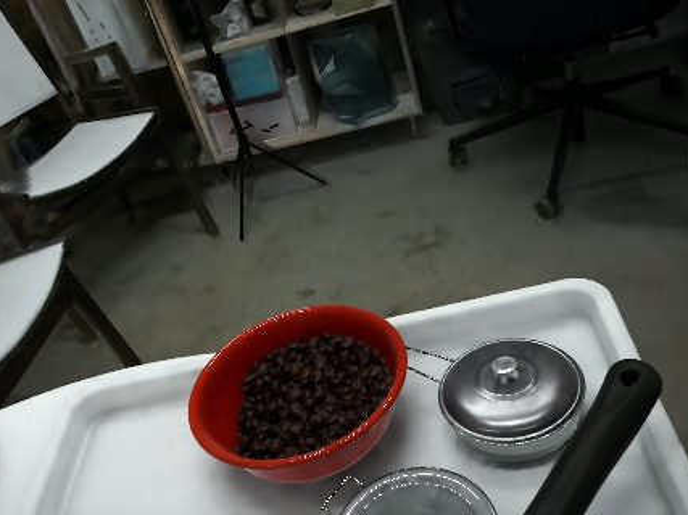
Question: Along the viewing direction, how far away is the office chair seen at (509, 20)?
(A) 310 cm
(B) 102 cm
(C) 178 cm
Answer: C

Question: Determine whether the red bowl seen at (215, 387) is located at a distance greater than 20 cm from the camera.
(A) No
(B) Yes
Answer: B

Question: Note to self: check how much farther the round lidded container seen at (532, 379) is from the camera than the spot at (608, 395).
(A) 18 cm
(B) 36 cm
(C) 4 cm
(D) 9 cm
Answer: D

Question: Camera distance of the black frying pan seen at (563, 483)?
(A) 19 cm
(B) 40 cm
(C) 14 cm
(D) 28 cm
Answer: B

